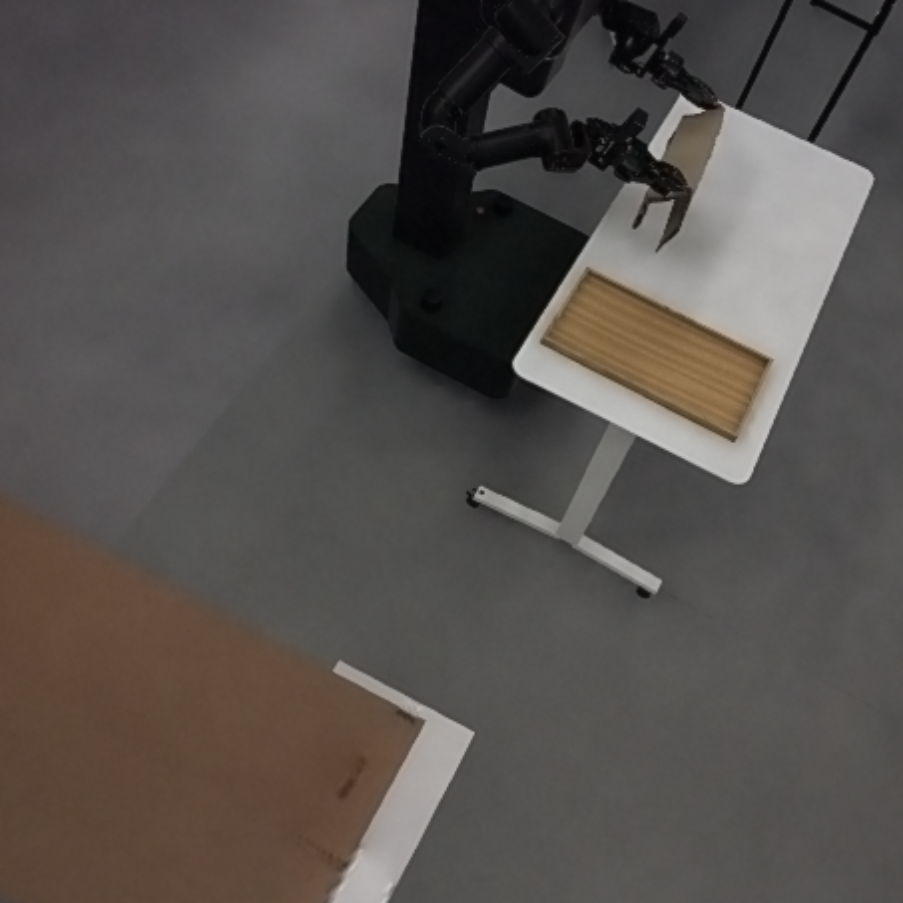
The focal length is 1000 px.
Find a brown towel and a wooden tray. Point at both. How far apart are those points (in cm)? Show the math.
Brown towel: pixel (690, 128), depth: about 246.4 cm
Wooden tray: pixel (602, 309), depth: about 239.3 cm
Difference in the image plane: about 51.3 cm
Depth difference = 246.4 - 239.3 = 7.1 cm
Distance = sqrt(difference in the image plane^2 + depth difference^2) = sqrt(51.3^2 + 7.1^2) = 51.8 cm
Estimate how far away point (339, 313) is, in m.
3.26
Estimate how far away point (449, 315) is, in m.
2.93
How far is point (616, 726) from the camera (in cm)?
270.9
